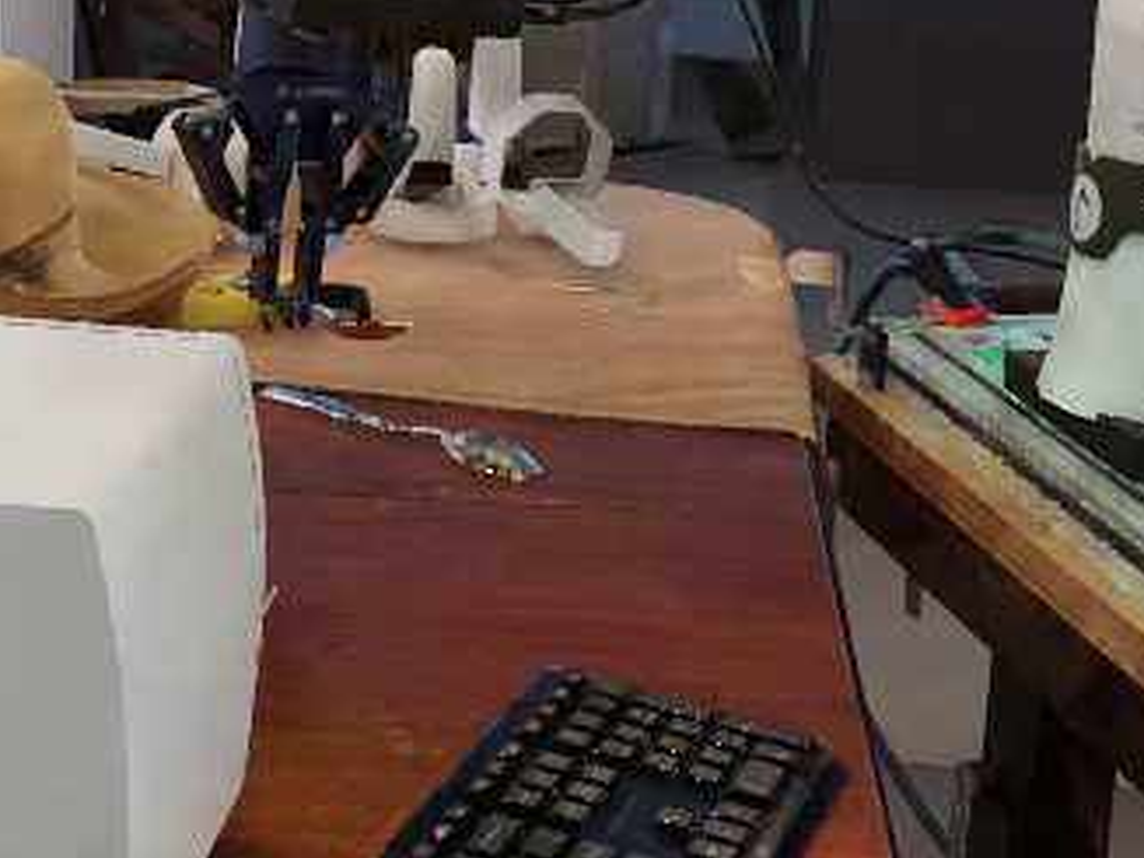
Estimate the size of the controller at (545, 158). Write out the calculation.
True size ≈ 10.3 cm
Endpoints: (538, 94), (555, 237)
Size in the image = √((555 - 538)² + (237 - 94)²) = 144 px
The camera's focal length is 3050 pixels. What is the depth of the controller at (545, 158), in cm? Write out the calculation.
Distance from the camera = focal length × true size / size in the image = 3050 × 10.3 / 144 = 218.2 cm
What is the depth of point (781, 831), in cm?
122.1
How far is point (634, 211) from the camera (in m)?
2.286
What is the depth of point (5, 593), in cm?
95.5
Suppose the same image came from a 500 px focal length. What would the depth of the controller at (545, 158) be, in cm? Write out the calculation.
Distance from the camera = focal length × true size / size in the image = 500 × 10.3 / 144 = 35.8 cm
